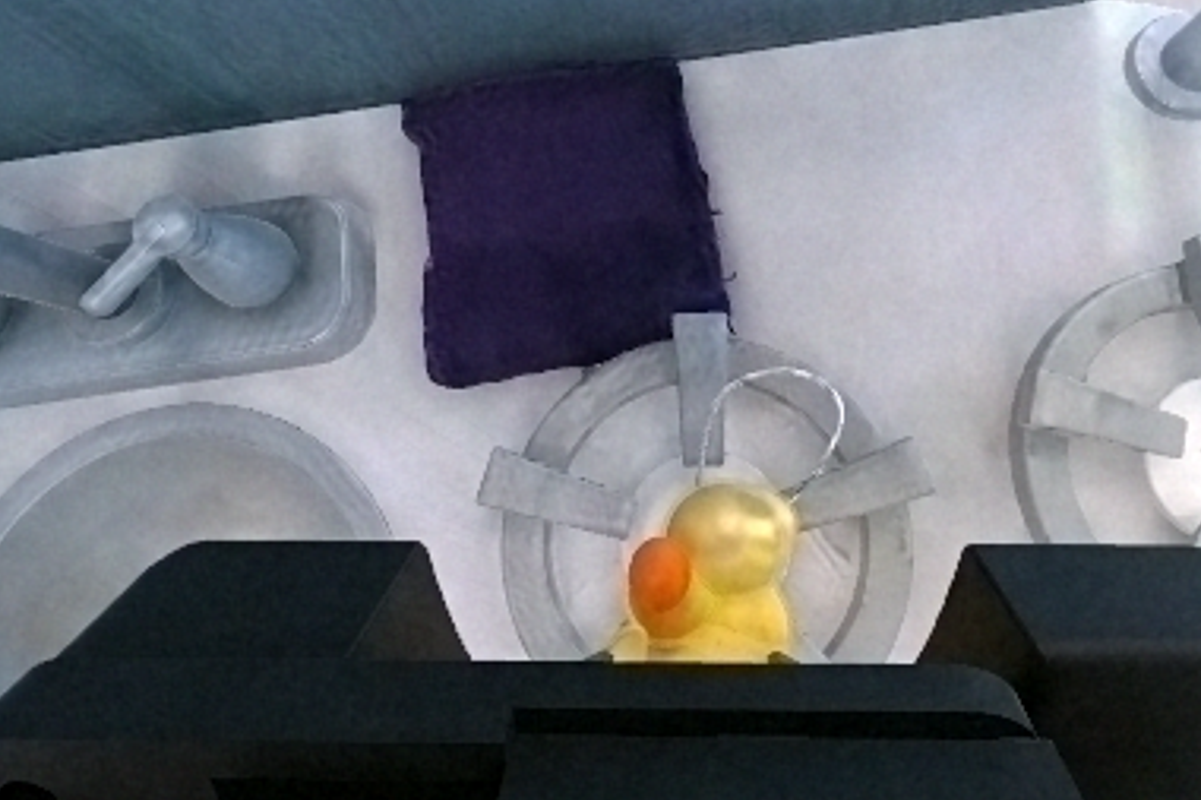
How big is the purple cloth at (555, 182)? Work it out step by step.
True size ≈ 11.0 cm
Edge pixels: (535, 67), (589, 366)
Apparent size = √((589 − 535)² + (366 − 67)²) = 304 px
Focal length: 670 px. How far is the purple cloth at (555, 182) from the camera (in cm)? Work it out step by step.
Depth = focal length × true size / apparent size = 670 × 11.0 / 304 = 24.2 cm
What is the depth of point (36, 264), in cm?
18.8
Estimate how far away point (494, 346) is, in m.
0.228
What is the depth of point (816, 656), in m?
0.190
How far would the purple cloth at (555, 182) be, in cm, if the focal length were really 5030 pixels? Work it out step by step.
Depth = focal length × true size / apparent size = 5030 × 11.0 / 304 = 182.0 cm
